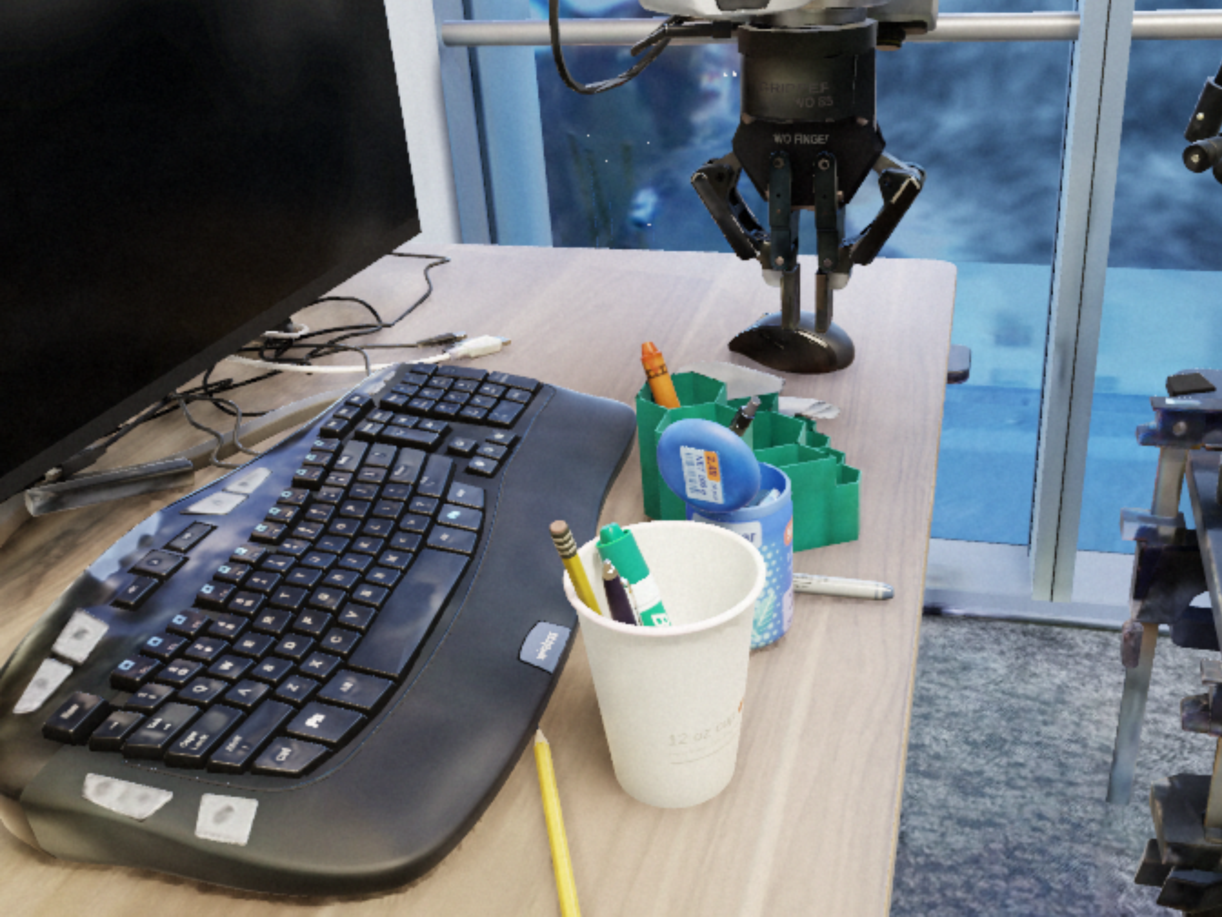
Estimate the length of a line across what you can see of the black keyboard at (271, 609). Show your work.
Physical span ≈ 26.1 cm
Endpoints: (96, 557), (552, 694)
Span in the image = sqrt((552 - 96)^2 + (694 - 557)^2) = 476 px
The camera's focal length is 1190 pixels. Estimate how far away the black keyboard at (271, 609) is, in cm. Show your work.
Distance = focal length * physical span / span in the image = 1190 * 26.1 / 476 = 65.2 cm
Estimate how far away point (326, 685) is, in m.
0.571
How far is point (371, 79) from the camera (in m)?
0.978
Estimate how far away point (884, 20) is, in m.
0.690
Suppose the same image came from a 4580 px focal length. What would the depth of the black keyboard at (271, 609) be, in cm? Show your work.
Distance = focal length * physical span / span in the image = 4580 * 26.1 / 476 = 251.1 cm
